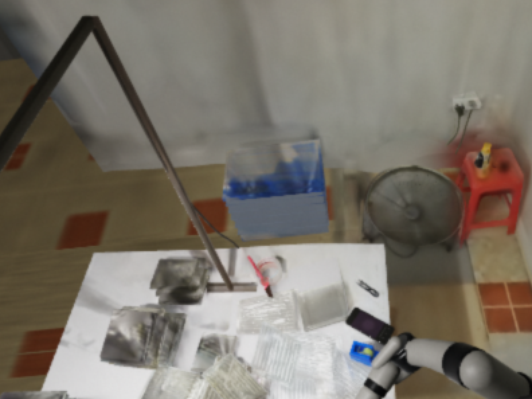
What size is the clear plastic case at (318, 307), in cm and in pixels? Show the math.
Real span ≈ 17.4 cm
Opposite edges: (299, 313), (346, 299)
Span in the image = √((346 - 299)² + (313 - 299)²) = 49 px
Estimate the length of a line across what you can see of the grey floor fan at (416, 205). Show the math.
Real span ≈ 56.7 cm
Opposite edges: (360, 203), (466, 208)
Span in the image = √((466 - 360)² + (208 - 203)²) = 106 px
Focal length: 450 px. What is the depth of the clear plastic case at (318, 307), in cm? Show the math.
Distance = focal length × real span / span in the image = 450 × 17.4 / 49 = 159.8 cm
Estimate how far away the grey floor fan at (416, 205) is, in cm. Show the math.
Distance = focal length × real span / span in the image = 450 × 56.7 / 106 = 240.7 cm
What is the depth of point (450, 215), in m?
2.338
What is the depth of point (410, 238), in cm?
250.9
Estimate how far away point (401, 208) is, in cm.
238.2
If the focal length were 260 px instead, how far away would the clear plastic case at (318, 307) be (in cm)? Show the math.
Distance = focal length × real span / span in the image = 260 × 17.4 / 49 = 92.3 cm
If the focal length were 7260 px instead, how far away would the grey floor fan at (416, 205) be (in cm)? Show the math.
Distance = focal length × real span / span in the image = 7260 × 56.7 / 106 = 3883.4 cm
